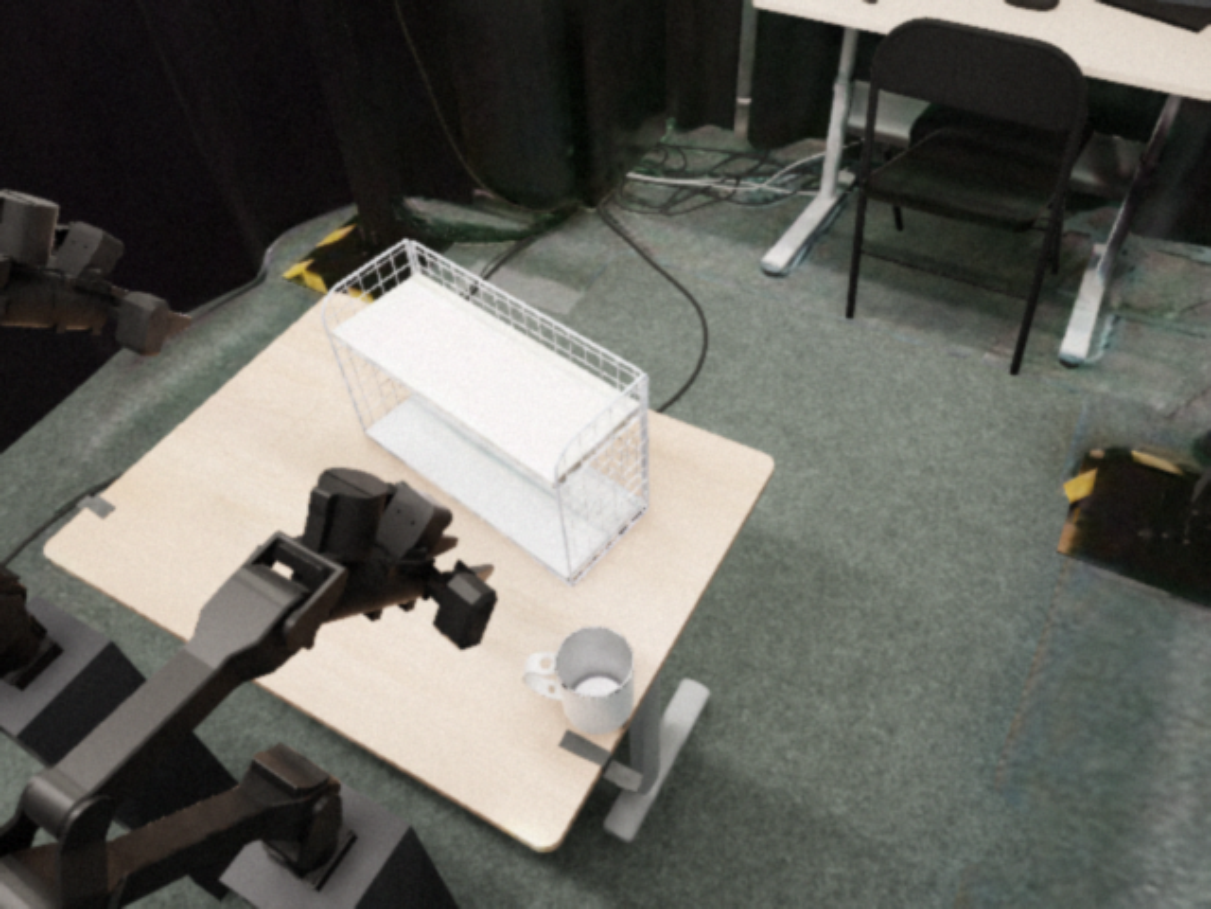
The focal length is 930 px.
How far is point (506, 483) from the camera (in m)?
1.254
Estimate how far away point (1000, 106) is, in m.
1.879
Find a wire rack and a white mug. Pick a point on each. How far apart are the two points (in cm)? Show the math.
Wire rack: pixel (532, 432), depth: about 106.1 cm
White mug: pixel (606, 688), depth: about 106.9 cm
Offset in the image plane: about 30.4 cm
Depth offset = 106.9 - 106.1 = 0.8 cm
Total distance = sqrt(offset in the image plane^2 + depth offset^2) = sqrt(30.4^2 + 0.8^2) = 30.4 cm
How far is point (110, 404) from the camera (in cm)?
235.1
